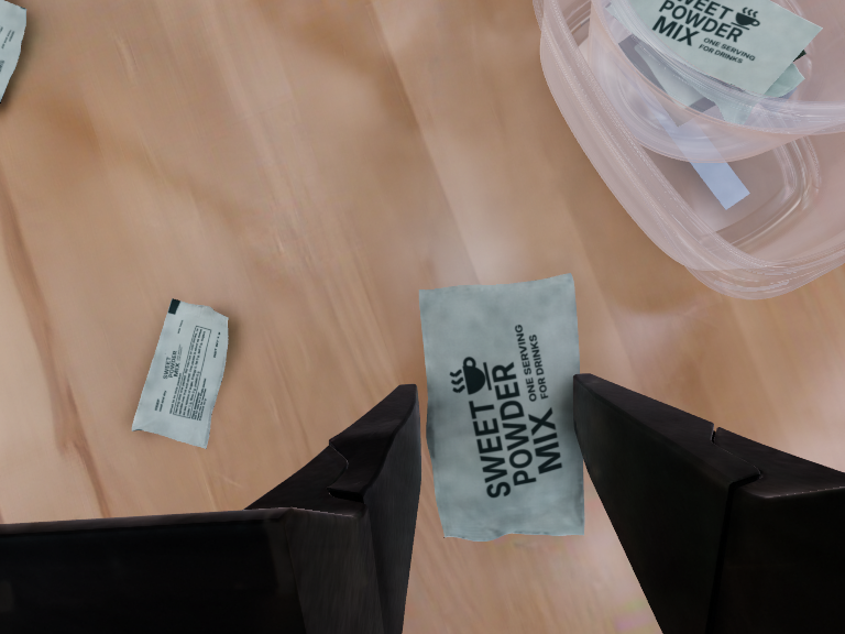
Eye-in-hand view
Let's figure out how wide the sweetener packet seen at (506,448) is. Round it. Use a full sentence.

Measured across, the sweetener packet seen at (506,448) comes to 0.03 metres.

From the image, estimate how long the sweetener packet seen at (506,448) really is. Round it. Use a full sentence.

In real life, the sweetener packet seen at (506,448) is about 0.06 metres long.

